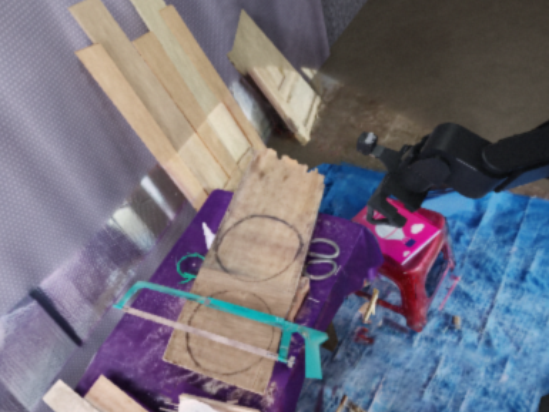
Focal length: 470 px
The distance from the camera to the point at (230, 337) comes out to 39.1 in.
The red plastic stool @ (415, 275) is at a depth of 55.0 in.
Checking the teal hacksaw @ (313, 368) against the brown wooden board @ (275, 194), the one with less depth is the teal hacksaw.
The camera's distance to the point at (283, 254) is greater than its distance to the point at (398, 190) by 13.1 in.
The picture puts the point at (193, 405) at a depth of 37.5 in.
